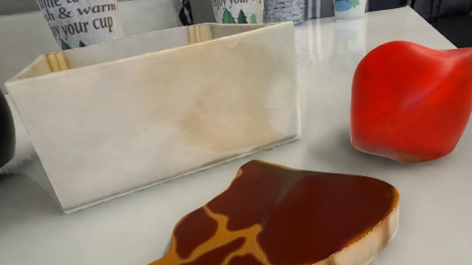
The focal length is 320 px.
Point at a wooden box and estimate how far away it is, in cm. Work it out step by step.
Pixel: (204, 105)
Opposite edges: (31, 141), (295, 55)
Size in the image = √((295 - 31)² + (141 - 55)²) = 278 px
True size ≈ 13.2 cm
Depth = focal length × true size / size in the image = 320 × 13.2 / 278 = 15.2 cm
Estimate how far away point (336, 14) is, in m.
0.70
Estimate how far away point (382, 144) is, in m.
0.14
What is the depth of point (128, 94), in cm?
14.3
